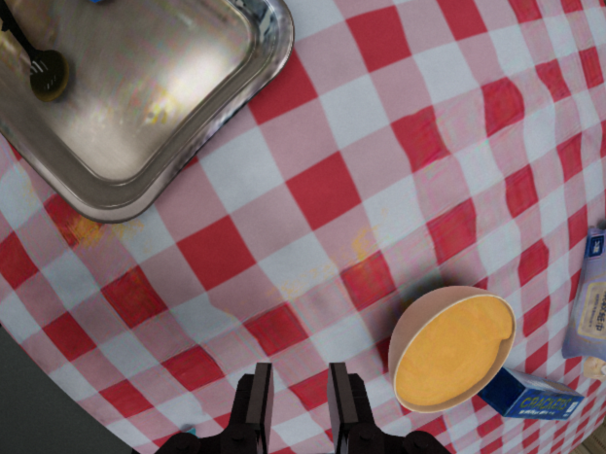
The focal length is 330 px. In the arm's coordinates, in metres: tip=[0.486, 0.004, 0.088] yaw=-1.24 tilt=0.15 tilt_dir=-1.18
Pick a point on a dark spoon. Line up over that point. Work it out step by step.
Dark spoon: pixel (47, 77)
Where the gripper would land: (274, 274)
Offset right in the image: about -0.162 m
Offset up in the image: about 0.160 m
Image right, in the arm's axes = (cos(yaw), sin(yaw)) = (cos(-1.24), sin(-1.24)) = (0.325, -0.946)
Image up, in the arm's axes = (-sin(yaw), cos(yaw)) = (0.946, 0.325)
Move = offset right * image right + offset up * image up = -0.162 * (0.325, -0.946) + 0.160 * (0.946, 0.325) = (0.099, 0.205) m
Target = tip + move = (0.486, 0.004) + (0.099, 0.205) = (0.585, 0.209) m
Length of the move = sqrt(0.099^2 + 0.205^2) = 0.228 m
Already lined up (within 0.02 m)? 0.228 >= 0.02, so no
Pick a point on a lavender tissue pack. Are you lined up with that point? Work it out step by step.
Lavender tissue pack: pixel (605, 283)
Where the gripper would land: (274, 274)
Offset right in the image: about 0.401 m
Offset up in the image: about -0.032 m
Image right, in the arm's axes = (cos(yaw), sin(yaw)) = (cos(-1.24), sin(-1.24)) = (0.325, -0.946)
Image up, in the arm's axes = (-sin(yaw), cos(yaw)) = (0.946, 0.325)
Move = offset right * image right + offset up * image up = 0.401 * (0.325, -0.946) + (-0.032) * (0.946, 0.325) = (0.100, -0.390) m
Target = tip + move = (0.486, 0.004) + (0.100, -0.390) = (0.586, -0.386) m
Length of the move = sqrt(0.100^2 + (-0.390)^2) = 0.403 m
Lined up (within 0.02 m)? 0.403 >= 0.02, so no
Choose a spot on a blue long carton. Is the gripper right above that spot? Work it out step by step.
Blue long carton: pixel (546, 404)
Where the gripper would land: (274, 274)
Offset right in the image: about 0.348 m
Offset up in the image: about -0.200 m
Image right, in the arm's axes = (cos(yaw), sin(yaw)) = (cos(-1.24), sin(-1.24)) = (0.325, -0.946)
Image up, in the arm's axes = (-sin(yaw), cos(yaw)) = (0.946, 0.325)
Move = offset right * image right + offset up * image up = 0.348 * (0.325, -0.946) + (-0.200) * (0.946, 0.325) = (-0.076, -0.394) m
Target = tip + move = (0.486, 0.004) + (-0.076, -0.394) = (0.410, -0.390) m
Length of the move = sqrt((-0.076)^2 + (-0.394)^2) = 0.401 m
Lined up (within 0.02 m)? 0.401 >= 0.02, so no
